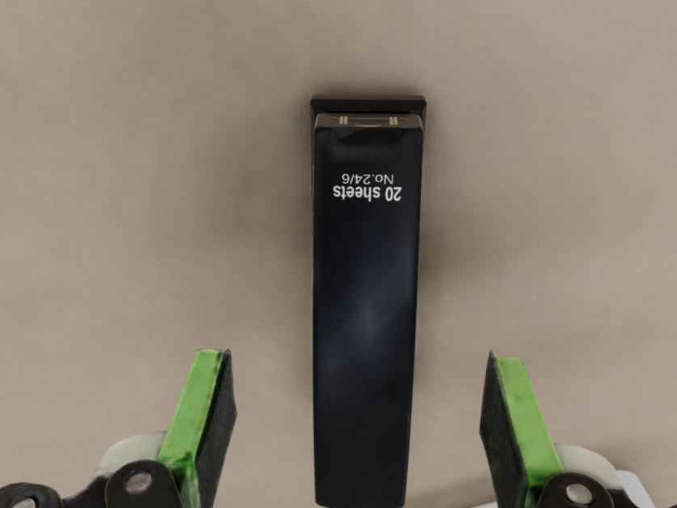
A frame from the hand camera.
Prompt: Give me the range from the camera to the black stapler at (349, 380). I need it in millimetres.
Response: Depth: 176 mm.

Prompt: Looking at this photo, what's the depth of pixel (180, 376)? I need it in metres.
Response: 0.244 m or so.

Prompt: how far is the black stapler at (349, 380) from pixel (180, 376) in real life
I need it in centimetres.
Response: That's roughly 9.3 cm.

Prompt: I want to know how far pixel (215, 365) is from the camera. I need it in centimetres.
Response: Around 14.6 cm.

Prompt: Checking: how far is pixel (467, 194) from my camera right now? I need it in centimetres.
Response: It's 20.5 cm away.

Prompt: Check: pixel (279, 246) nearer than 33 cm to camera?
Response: yep

